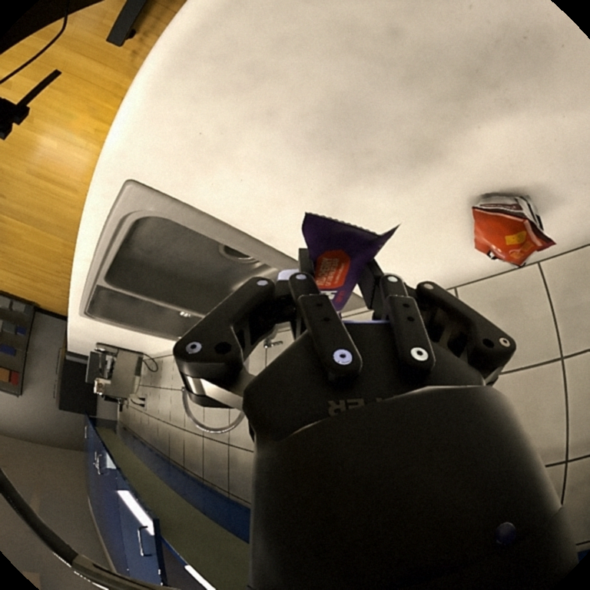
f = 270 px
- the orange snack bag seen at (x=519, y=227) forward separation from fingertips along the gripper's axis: 7.3 cm
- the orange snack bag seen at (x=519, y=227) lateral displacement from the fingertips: Right 23.5 cm
